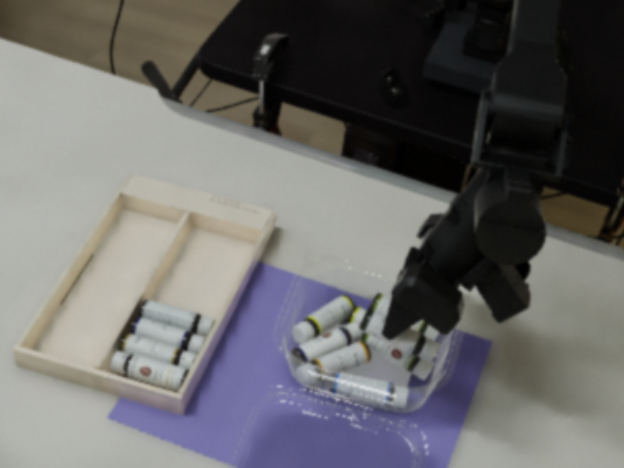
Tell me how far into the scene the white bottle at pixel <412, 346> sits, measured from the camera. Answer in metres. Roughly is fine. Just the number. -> 0.99
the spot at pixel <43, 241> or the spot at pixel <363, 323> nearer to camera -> spot at pixel <363, 323>
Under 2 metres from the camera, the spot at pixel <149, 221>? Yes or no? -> Yes.
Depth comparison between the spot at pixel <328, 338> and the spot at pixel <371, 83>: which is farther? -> spot at pixel <371, 83>
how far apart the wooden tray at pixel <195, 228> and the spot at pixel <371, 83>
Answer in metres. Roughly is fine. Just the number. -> 0.35
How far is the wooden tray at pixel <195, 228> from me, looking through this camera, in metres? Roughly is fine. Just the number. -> 1.20
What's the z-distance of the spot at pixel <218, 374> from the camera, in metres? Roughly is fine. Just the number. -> 1.06
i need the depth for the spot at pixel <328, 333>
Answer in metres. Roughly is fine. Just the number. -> 1.08
